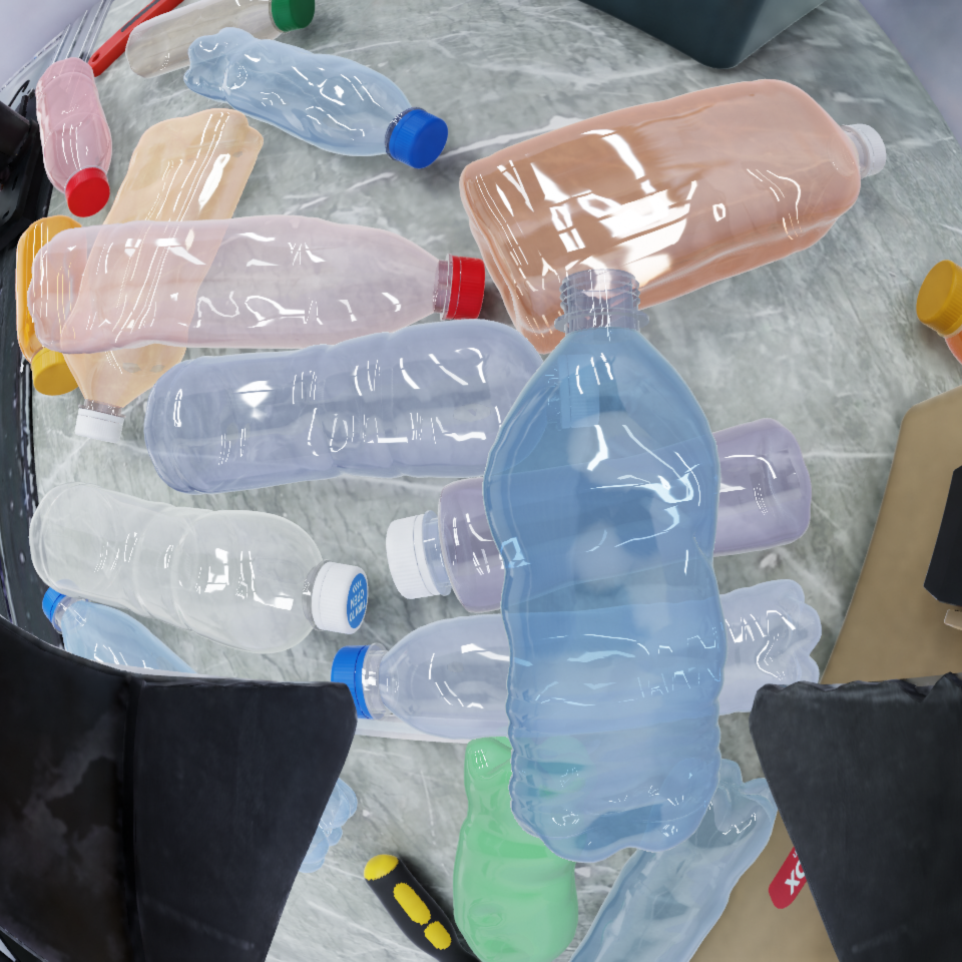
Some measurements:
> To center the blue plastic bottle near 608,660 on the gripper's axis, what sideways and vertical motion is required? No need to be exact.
right: 2 cm, down: 4 cm
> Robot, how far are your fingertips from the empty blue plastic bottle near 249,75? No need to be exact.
about 35 cm
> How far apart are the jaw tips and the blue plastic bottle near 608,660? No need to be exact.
about 7 cm
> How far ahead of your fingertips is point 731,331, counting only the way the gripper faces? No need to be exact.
about 18 cm
